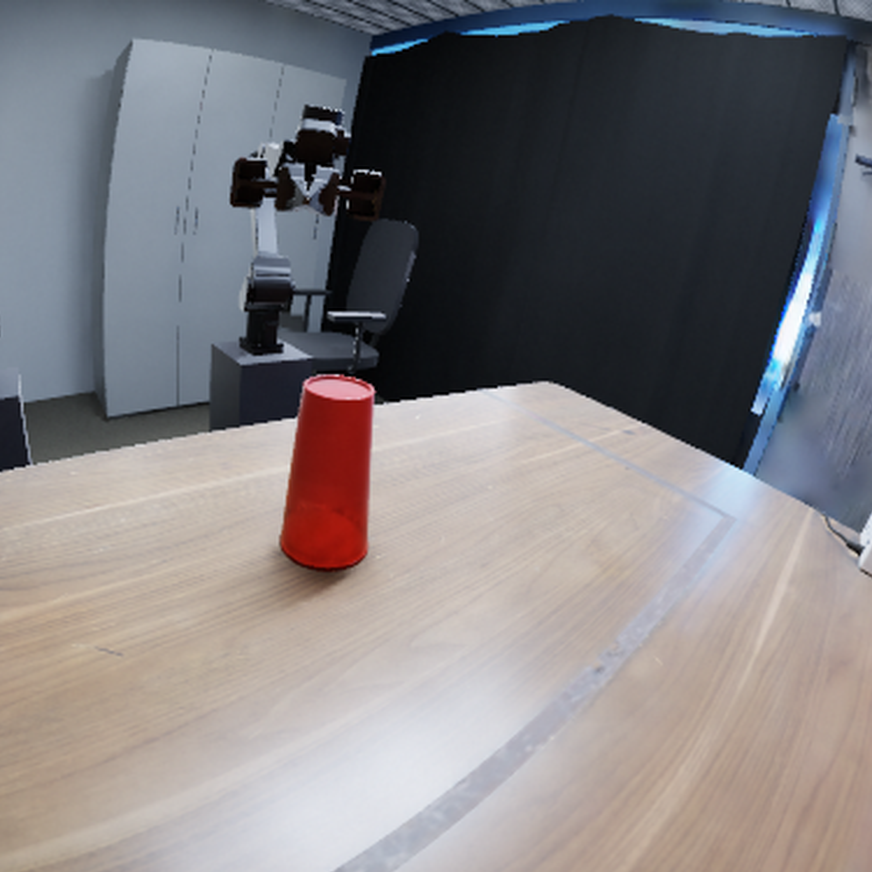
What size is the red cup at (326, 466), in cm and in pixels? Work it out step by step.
Real size ≈ 15.0 cm
Edge pixels: (323, 571), (330, 374)
Size in the image = √((330 - 323)² + (571 - 374)²) = 197 px
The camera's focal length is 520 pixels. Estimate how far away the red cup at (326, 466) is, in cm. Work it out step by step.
Depth = focal length · real size / size in the image = 520 · 15.0 / 197 = 39.6 cm
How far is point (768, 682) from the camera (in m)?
0.330
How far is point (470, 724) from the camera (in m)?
0.279
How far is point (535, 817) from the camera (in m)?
0.224
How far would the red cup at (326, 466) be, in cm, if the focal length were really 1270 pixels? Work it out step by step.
Depth = focal length · real size / size in the image = 1270 · 15.0 / 197 = 96.7 cm
